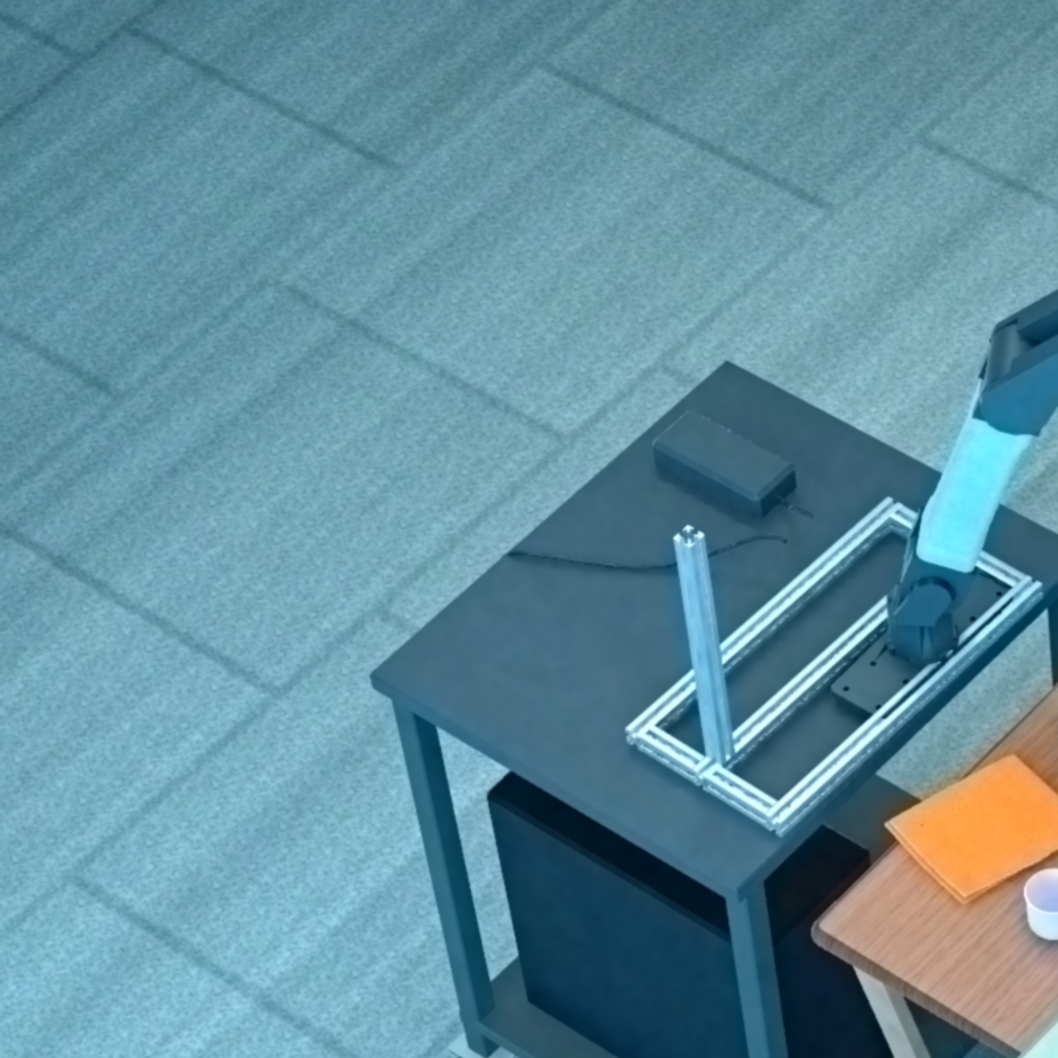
the orange cloth span across: 0.5 feet
the orange cloth range from camera: 14.3 feet
